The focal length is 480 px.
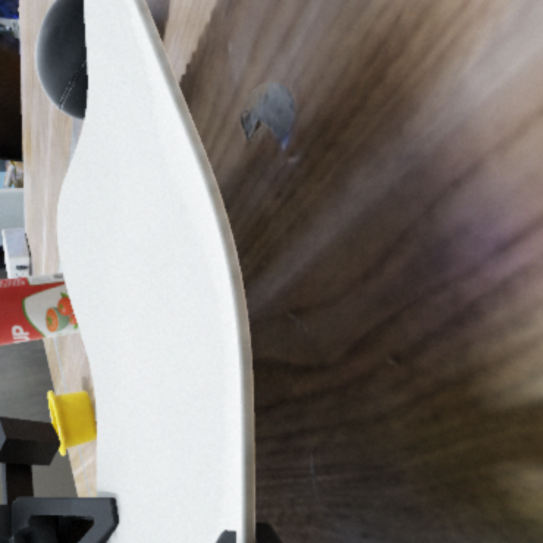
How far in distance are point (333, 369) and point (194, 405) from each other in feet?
0.15

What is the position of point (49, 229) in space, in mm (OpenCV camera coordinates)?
(-321, -56, 669)

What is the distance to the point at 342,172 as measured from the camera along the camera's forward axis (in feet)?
0.48

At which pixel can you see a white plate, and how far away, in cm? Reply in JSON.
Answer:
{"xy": [129, 213], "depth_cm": 20.3}

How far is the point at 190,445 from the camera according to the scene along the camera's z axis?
0.16 meters

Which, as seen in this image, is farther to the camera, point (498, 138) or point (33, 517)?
point (33, 517)

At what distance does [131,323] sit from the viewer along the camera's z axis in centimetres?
21.9

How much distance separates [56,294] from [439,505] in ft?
1.40

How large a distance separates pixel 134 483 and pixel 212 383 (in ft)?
0.42

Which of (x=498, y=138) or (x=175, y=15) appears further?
(x=175, y=15)

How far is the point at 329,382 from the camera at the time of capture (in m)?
0.16

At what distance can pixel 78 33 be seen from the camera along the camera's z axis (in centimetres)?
22.7

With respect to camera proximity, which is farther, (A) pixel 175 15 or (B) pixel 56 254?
(B) pixel 56 254

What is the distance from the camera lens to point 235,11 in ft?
0.62

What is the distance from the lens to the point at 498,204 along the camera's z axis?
0.11m

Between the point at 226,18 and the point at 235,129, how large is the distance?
0.124 ft

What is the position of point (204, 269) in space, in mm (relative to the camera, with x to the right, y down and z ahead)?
(-19, 1, 132)

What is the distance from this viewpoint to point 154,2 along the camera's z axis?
24.9 centimetres
